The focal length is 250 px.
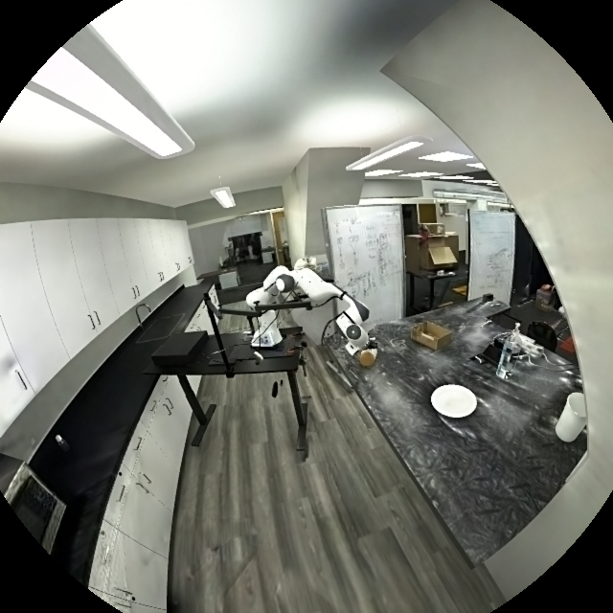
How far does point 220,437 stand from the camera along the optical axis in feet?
6.937

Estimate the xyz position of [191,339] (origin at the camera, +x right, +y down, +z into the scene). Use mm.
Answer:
(-920, 264, 1806)

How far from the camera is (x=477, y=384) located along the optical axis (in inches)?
39.91

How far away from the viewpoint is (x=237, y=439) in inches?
82.12

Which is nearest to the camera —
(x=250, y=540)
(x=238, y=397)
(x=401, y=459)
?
(x=401, y=459)

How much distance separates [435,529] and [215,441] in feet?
6.738

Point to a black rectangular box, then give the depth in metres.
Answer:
(192, 343), 1.737 metres

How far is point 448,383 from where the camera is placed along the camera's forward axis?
1084mm

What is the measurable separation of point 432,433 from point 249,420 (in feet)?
6.477

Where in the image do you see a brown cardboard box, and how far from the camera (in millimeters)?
[426,332], 1601 millimeters

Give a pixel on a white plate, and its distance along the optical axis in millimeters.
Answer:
[456, 405], 930 millimeters

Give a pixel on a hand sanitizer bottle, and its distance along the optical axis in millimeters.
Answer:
[507, 373], 960 millimeters

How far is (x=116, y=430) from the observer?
1.102 m

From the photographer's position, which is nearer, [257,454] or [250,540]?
[250,540]

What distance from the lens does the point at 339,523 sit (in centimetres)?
120.7

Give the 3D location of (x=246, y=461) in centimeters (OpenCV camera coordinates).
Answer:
(-52.6, 136.0, 182.7)

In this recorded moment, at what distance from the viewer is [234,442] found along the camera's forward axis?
205.1 centimetres

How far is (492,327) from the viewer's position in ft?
4.856

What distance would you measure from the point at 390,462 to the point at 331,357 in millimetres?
1776

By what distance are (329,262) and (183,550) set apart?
108.63 inches

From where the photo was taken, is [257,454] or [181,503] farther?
[257,454]
